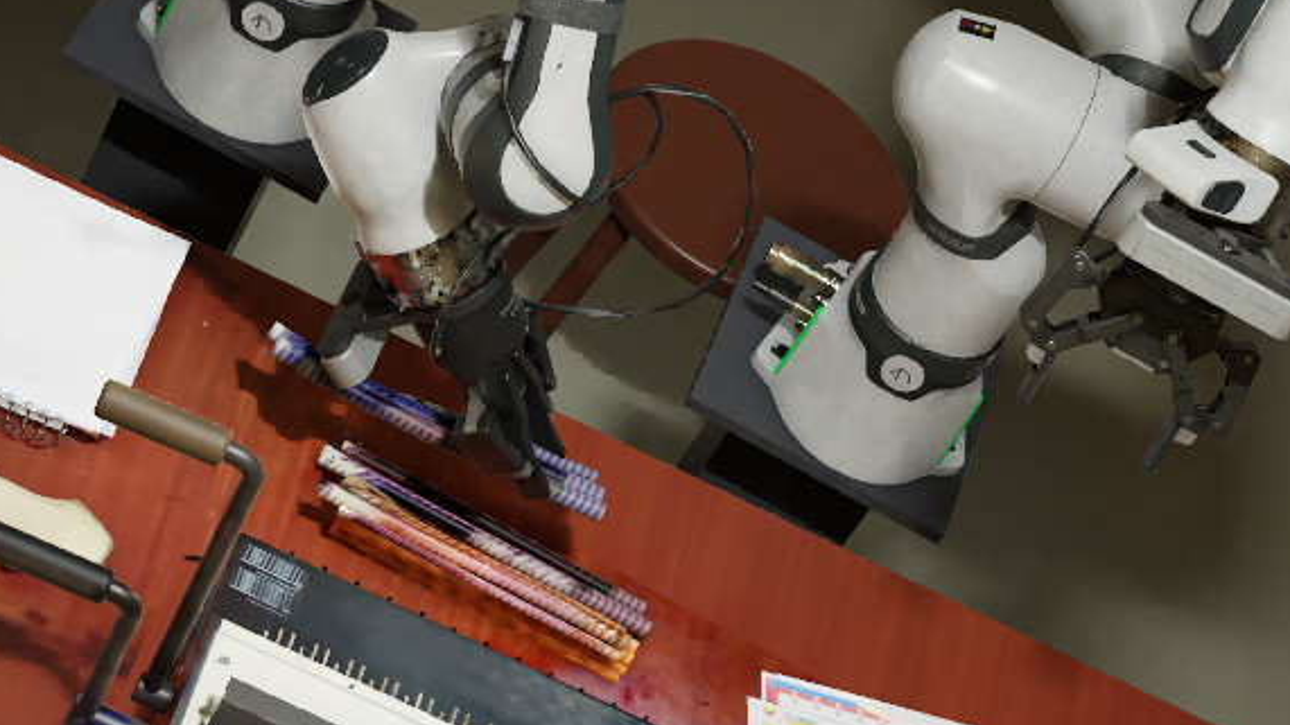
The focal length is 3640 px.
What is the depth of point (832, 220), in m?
3.433
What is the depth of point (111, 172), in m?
2.929
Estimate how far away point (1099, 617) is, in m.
3.918
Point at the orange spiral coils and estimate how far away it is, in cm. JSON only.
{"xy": [362, 516], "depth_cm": 255.1}
